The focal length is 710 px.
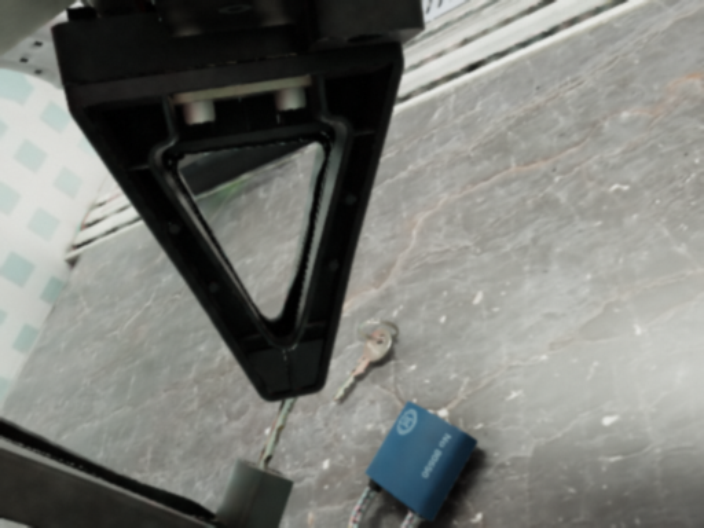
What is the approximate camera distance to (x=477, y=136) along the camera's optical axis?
380mm

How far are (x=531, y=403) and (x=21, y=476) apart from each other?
0.620ft

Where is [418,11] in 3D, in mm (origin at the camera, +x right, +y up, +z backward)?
(12, 45, -127)

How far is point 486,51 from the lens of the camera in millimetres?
427

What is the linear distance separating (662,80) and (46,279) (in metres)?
0.666

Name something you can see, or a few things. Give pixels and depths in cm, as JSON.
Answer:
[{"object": "key", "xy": [376, 352], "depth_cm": 33.3}, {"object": "blue padlock", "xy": [426, 464], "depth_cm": 26.0}]

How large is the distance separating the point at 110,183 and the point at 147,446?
493 mm

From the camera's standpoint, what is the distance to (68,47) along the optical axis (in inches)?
5.10

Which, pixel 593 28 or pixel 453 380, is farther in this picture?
pixel 593 28

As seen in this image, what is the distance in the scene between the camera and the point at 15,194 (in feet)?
2.506

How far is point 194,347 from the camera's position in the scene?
466mm

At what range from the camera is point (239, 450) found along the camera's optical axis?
369mm

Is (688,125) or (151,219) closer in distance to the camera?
(151,219)

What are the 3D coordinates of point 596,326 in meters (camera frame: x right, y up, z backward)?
(0.091, -0.023, -0.262)

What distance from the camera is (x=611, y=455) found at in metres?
0.231

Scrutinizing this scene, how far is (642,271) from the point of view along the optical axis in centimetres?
26.2

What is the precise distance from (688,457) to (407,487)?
0.317ft

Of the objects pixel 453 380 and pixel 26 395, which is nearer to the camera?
pixel 453 380
